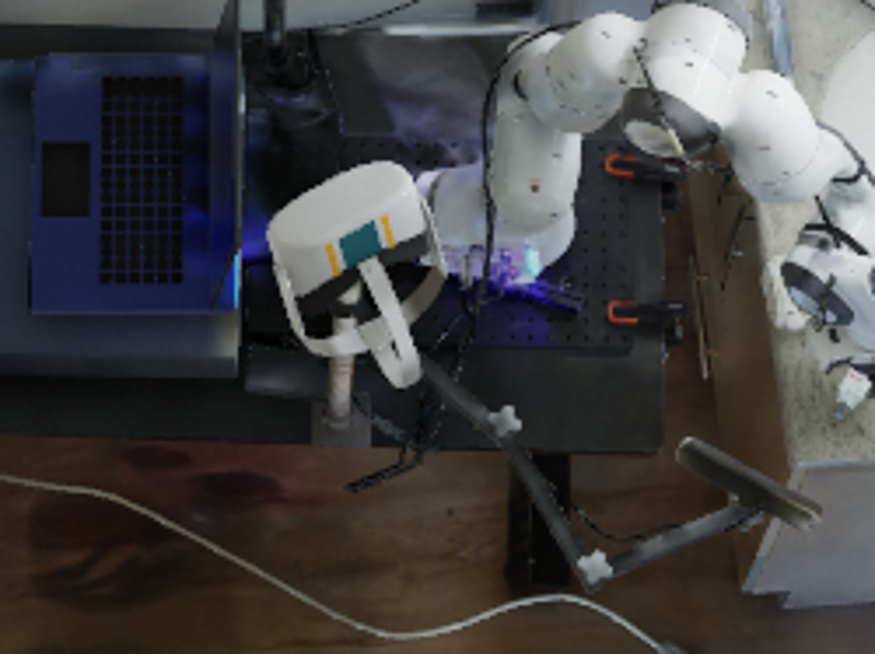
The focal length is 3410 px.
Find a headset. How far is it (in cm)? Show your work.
Location: (351, 218)
Opposite edges: (287, 304), (444, 260)
Size in the image = √((444 − 287)² + (304 − 260)²) = 163 px
Actual size ≈ 19.9 cm
Distance = focal length × actual size / size in the image = 3410 × 19.9 / 163 = 416.3 cm
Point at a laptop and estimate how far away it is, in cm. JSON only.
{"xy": [99, 187], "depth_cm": 458.5}
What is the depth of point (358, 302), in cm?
410.3
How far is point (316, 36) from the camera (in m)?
4.82
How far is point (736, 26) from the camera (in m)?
4.04
